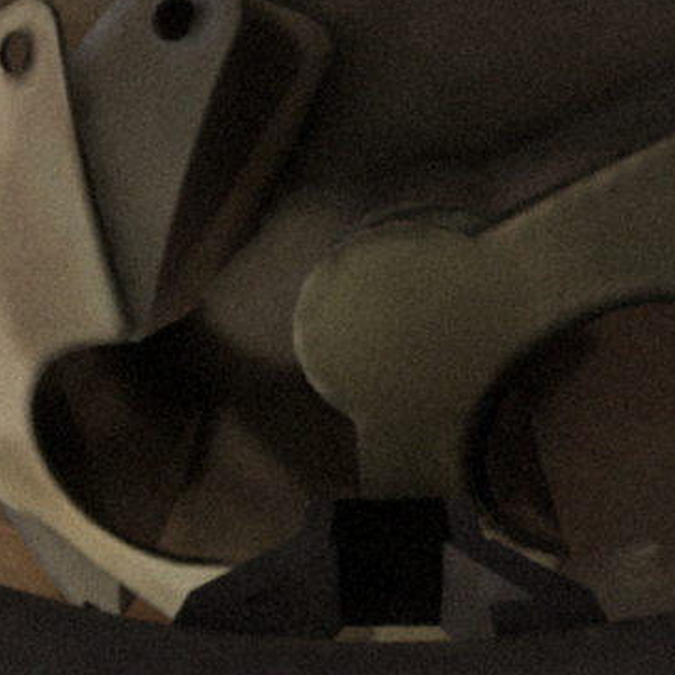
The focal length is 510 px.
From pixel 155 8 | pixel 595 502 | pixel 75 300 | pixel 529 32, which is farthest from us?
pixel 595 502

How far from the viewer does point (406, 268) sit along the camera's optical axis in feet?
0.243

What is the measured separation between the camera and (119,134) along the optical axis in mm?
76

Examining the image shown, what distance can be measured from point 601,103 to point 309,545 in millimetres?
133

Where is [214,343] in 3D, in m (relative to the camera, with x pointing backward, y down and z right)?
(-0.175, 0.002, -0.043)

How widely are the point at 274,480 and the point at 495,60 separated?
0.561 ft

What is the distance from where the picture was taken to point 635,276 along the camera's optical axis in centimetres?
6.9

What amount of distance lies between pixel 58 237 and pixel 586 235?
9.0cm

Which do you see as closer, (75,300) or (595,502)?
(75,300)

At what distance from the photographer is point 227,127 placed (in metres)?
0.083

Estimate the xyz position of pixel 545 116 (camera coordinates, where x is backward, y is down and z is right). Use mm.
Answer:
(-123, -62, 56)

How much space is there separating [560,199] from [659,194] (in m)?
0.016

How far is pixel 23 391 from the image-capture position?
0.339 feet

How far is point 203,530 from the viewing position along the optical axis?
0.226 m

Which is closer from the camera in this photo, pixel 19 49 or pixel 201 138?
pixel 201 138

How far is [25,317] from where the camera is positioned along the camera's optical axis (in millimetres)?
93

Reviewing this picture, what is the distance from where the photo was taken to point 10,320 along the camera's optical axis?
9.5 centimetres
